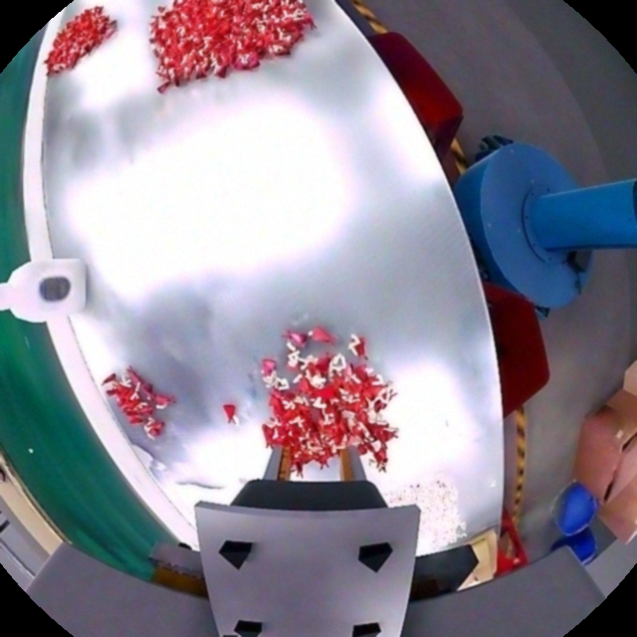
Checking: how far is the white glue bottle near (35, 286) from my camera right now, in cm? Approximately 11 centimeters.
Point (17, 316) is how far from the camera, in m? About 0.10 meters from the camera.
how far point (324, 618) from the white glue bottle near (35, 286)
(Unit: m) Somewhere around 0.21 meters.
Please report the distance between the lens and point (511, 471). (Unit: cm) The camera is 111 centimeters from point (511, 471).
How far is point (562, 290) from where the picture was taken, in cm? About 66 centimeters from the camera.
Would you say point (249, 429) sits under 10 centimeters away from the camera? No.
